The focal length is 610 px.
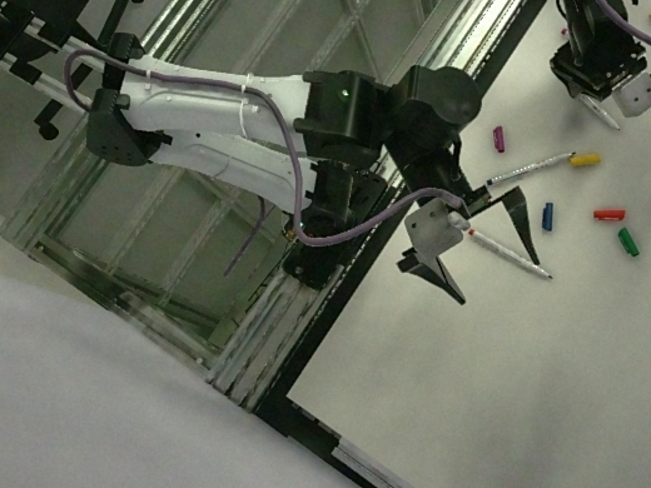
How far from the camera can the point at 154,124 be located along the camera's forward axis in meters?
0.64

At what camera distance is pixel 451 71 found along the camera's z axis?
1.807 ft

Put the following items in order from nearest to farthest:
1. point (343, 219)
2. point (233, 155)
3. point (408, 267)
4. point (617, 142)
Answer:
point (408, 267)
point (233, 155)
point (343, 219)
point (617, 142)

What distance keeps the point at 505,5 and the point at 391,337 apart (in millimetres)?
577

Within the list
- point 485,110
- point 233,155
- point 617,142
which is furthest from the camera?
point 485,110

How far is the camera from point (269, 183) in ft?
2.49

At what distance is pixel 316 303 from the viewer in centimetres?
91.5

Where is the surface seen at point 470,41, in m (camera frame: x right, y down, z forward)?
(0.236, -0.330, 0.990)

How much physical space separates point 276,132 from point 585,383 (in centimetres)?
50.9

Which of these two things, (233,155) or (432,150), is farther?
(233,155)

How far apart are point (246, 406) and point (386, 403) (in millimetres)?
207

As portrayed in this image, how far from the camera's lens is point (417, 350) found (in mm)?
847

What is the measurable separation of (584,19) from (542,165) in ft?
0.79

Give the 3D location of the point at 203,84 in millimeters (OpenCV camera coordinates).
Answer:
(-115, -152, 605)

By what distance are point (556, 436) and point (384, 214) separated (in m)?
0.46

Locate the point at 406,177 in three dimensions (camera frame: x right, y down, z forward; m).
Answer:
(0.083, -0.069, 0.625)

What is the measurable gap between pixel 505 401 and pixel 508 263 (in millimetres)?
193

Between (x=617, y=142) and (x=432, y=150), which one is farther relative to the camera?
(x=617, y=142)

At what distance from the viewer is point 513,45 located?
3.252ft

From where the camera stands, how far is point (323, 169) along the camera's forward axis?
796 millimetres

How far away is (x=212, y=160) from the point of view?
0.72 m

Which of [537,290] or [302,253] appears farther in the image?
[302,253]

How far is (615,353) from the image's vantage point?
767mm
